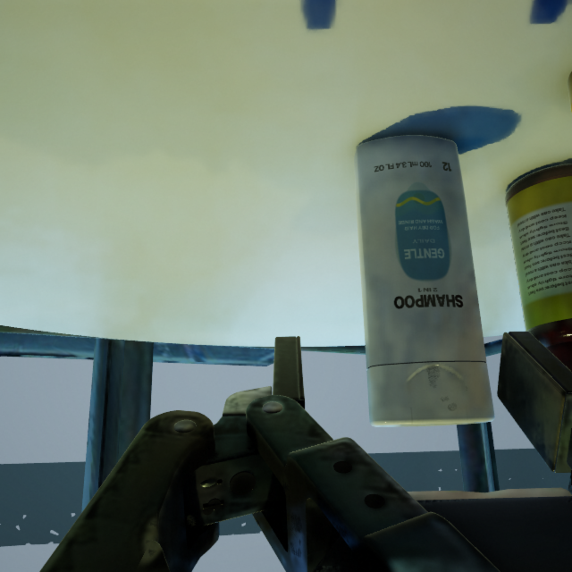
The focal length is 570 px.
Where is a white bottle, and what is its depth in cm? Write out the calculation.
Position in the image: (404, 221)
Endpoints: (410, 135), (426, 362)
Span in the image = sqrt((426 - 410)^2 + (362 - 135)^2) = 228 px
True span ≈ 9.6 cm
Distance = focal length * true span / span in the image = 570 * 9.6 / 228 = 24.0 cm
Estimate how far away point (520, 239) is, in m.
0.28
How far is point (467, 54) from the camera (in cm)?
19.3
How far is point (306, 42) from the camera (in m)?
0.18
